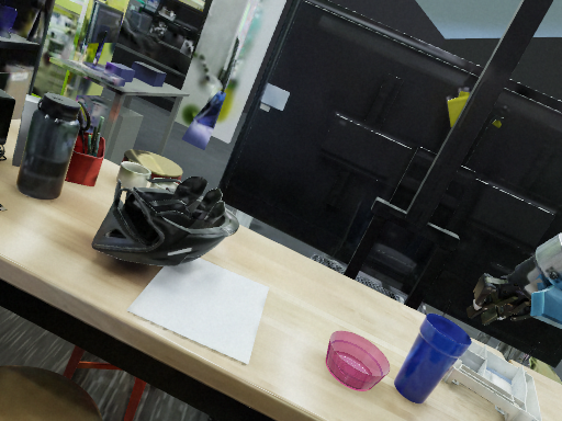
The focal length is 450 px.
Between the dark water bottle and the blue cup @ 440,339, the bigger item is the dark water bottle.
Checking the dark water bottle against the blue cup @ 440,339, the one with less depth is the blue cup.
The breadth of the pink bowl is about 116 mm.
The black bike helmet is roughly 172 mm across.
In camera coordinates, the black bike helmet has a depth of 963 mm.
